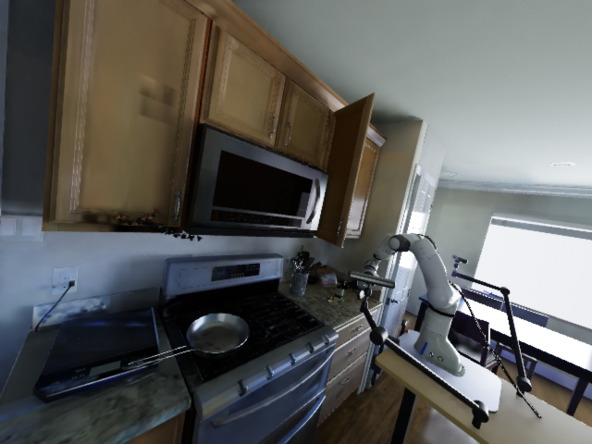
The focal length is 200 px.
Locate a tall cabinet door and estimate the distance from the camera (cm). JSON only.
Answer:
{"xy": [140, 175], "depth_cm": 73.3}

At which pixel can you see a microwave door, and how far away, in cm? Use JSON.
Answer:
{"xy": [251, 185], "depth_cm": 94.1}

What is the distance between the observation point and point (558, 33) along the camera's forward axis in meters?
0.79

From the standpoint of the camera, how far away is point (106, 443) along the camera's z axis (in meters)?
0.53

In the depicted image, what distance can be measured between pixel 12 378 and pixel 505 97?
98.41 inches

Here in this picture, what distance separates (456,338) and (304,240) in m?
1.91

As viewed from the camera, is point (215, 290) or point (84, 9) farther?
point (215, 290)

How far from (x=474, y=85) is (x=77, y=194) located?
1.89 meters

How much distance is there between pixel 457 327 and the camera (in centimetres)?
190.1

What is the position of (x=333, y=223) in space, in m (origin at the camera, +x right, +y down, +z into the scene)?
(0.222, 0.008, 1.211)

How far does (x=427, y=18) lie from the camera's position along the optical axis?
32.57 inches

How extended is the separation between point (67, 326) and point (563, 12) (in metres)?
2.15

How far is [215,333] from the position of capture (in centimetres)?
95.8

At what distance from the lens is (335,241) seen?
1161 millimetres

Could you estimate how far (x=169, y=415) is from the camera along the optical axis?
0.63 meters

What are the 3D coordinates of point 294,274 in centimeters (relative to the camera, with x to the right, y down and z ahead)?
(-1.1, 39.9, 156.3)

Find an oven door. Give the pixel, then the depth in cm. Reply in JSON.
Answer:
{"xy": [306, 376], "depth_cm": 91.5}

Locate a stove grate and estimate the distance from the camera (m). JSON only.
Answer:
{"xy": [254, 346], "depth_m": 0.944}

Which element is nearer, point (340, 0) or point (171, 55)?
point (171, 55)

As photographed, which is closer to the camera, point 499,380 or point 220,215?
point 220,215

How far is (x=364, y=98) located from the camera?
1.09m
